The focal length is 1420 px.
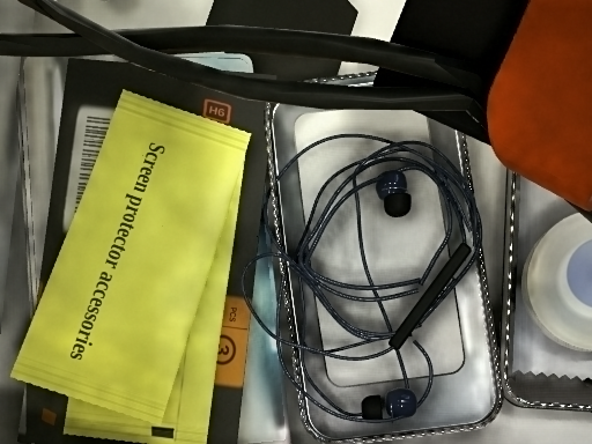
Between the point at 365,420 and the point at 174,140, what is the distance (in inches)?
5.54

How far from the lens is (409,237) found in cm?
60.0

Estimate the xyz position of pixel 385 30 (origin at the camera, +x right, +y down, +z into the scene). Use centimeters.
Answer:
(3.9, -8.3, 61.8)

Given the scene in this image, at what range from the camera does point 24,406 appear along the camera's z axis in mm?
580

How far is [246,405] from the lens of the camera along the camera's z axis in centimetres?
58.6

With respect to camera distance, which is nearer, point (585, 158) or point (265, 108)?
point (585, 158)

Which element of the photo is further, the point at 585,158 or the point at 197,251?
the point at 197,251

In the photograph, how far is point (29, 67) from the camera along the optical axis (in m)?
0.612

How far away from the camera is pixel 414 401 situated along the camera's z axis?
0.576m

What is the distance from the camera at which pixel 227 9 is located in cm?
62.2

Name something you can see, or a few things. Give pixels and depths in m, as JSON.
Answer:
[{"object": "earphones", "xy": [394, 183], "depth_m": 0.593}, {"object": "flat yellow sachet", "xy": [117, 309], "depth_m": 0.580}]

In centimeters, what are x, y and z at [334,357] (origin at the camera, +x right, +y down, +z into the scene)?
(1.6, 5.5, 57.8)

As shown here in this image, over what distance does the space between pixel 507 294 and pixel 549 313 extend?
0.025 meters

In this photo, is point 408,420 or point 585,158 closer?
point 585,158

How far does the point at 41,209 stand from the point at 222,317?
0.298 feet

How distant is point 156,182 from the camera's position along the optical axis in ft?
1.937

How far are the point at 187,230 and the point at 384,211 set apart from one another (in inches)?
3.31

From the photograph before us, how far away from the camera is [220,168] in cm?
59.3
